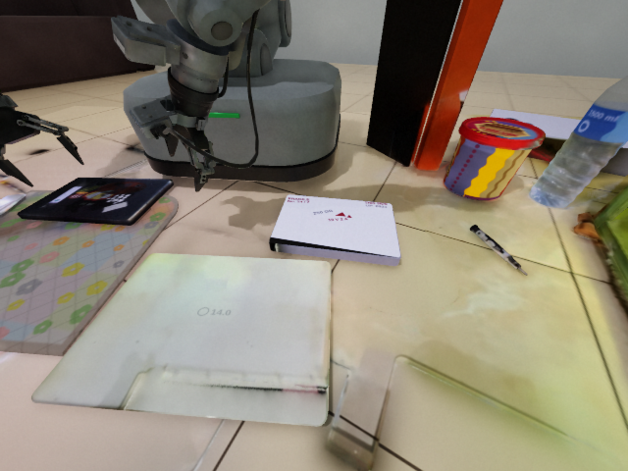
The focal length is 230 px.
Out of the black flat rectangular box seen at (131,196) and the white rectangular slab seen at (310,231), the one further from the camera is the black flat rectangular box.
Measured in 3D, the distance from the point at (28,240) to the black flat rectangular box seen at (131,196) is 216 mm.
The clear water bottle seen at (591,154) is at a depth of 493 mm.
